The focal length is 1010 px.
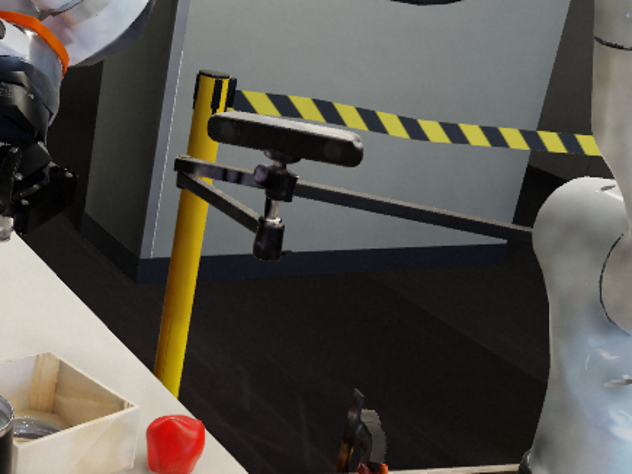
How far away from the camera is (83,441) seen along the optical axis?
85.5cm

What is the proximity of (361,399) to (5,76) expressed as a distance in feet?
1.839

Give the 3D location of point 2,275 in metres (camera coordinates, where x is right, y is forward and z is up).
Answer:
(-0.406, 1.285, -0.050)

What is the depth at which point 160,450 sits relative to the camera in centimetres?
90.4

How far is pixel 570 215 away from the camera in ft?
2.801

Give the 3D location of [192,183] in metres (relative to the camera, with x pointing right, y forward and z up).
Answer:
(-0.154, 1.252, 0.066)

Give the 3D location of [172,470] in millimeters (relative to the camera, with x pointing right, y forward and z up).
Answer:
(-130, 909, -211)

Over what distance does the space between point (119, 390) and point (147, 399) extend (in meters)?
0.032

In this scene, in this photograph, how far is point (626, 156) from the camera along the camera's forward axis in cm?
74.8

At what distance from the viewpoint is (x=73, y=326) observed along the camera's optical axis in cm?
118.3

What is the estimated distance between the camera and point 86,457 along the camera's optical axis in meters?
0.865

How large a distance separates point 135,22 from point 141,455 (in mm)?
400

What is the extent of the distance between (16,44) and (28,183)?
0.124 metres

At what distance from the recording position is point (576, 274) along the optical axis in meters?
0.836

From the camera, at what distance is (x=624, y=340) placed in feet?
2.804

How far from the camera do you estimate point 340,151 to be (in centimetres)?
103.6

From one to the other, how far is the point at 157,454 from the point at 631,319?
0.424 m

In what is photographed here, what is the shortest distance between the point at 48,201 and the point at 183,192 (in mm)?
1411
